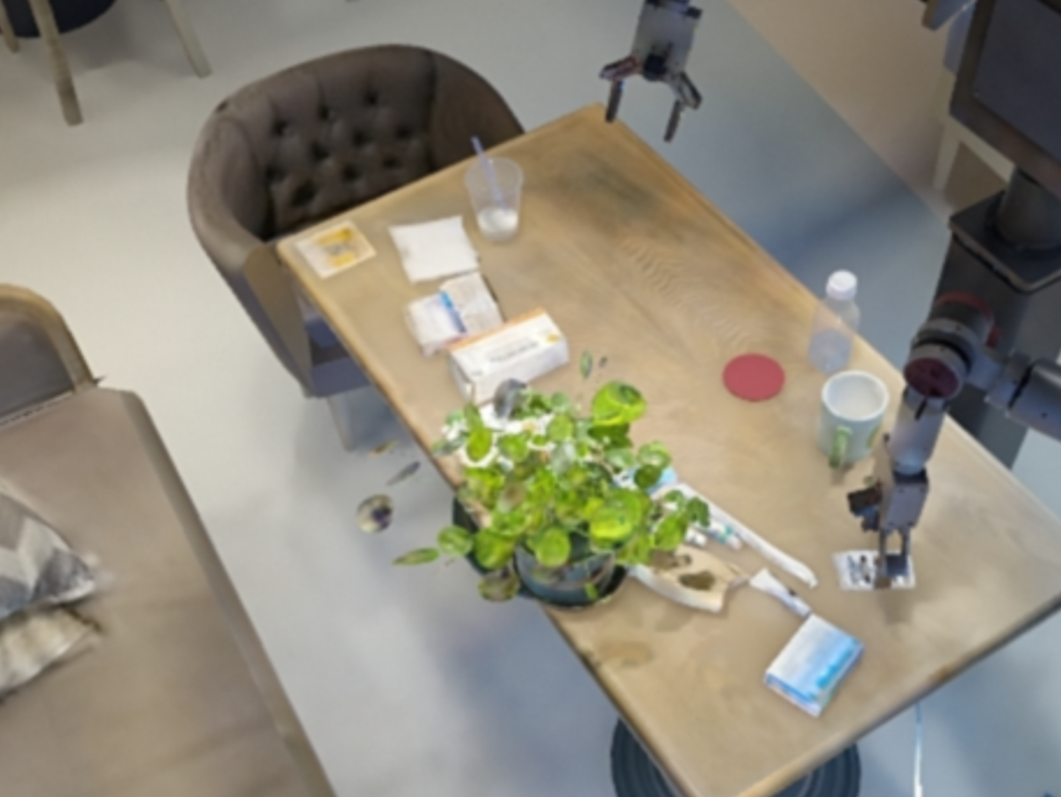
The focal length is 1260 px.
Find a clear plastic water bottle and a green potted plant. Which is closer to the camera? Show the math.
Clear plastic water bottle: pixel (834, 328), depth ≈ 175.5 cm
Green potted plant: pixel (579, 528), depth ≈ 158.3 cm
Comparison: 158.3 < 175.5
Closer to the camera: green potted plant
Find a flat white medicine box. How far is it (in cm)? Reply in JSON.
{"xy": [435, 310], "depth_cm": 192.5}
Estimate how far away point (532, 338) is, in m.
1.840
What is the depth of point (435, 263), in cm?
200.8
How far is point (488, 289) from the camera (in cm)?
197.0
